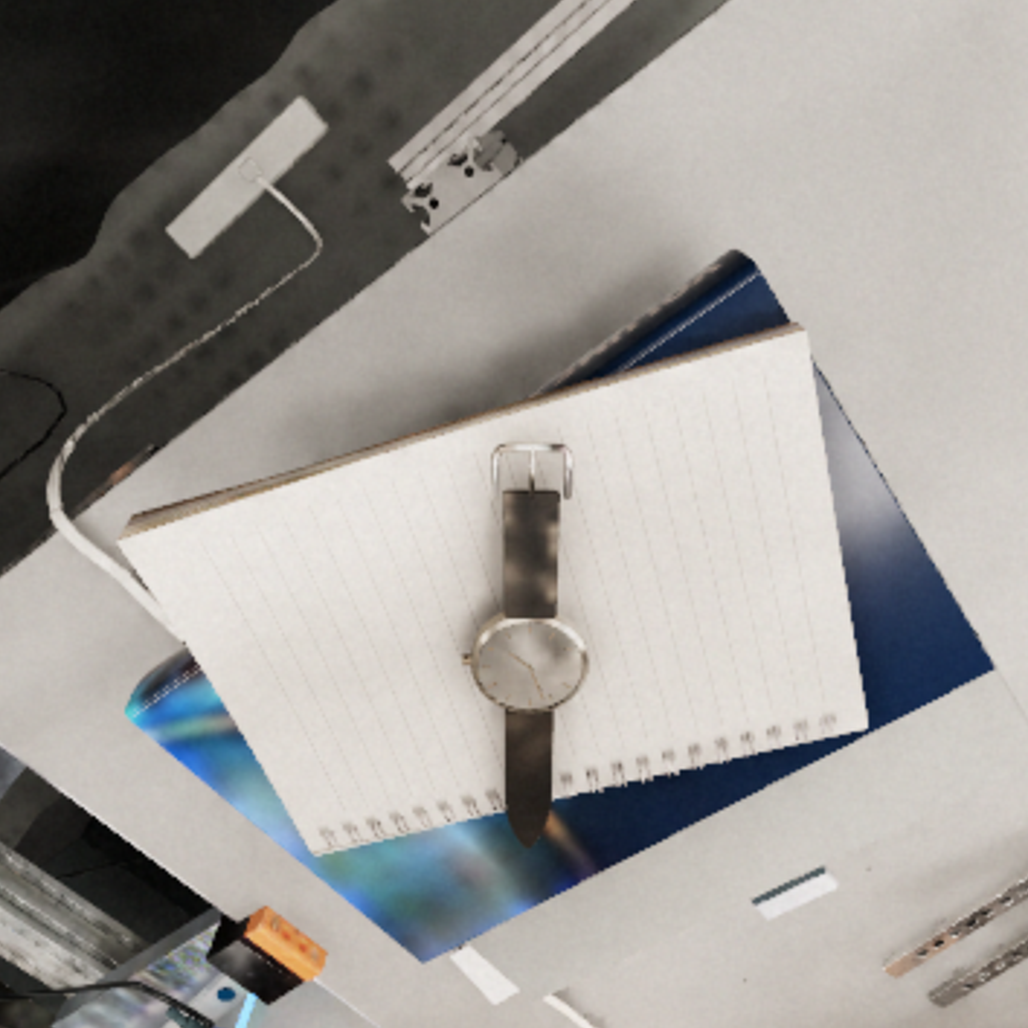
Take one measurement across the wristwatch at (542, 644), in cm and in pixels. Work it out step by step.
Real span ≈ 3.2 cm
Edges: (474, 644), (585, 644)
Span in the image = 585 - 474 = 111 px
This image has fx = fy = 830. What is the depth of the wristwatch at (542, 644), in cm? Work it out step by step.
Distance = focal length × real span / span in the image = 830 × 3.2 / 111 = 23.9 cm
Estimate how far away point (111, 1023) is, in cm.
74.0
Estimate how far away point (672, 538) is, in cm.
23.2
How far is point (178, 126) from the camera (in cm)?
96.3
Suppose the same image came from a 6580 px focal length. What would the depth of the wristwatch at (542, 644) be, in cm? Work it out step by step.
Distance = focal length × real span / span in the image = 6580 × 3.2 / 111 = 189.7 cm
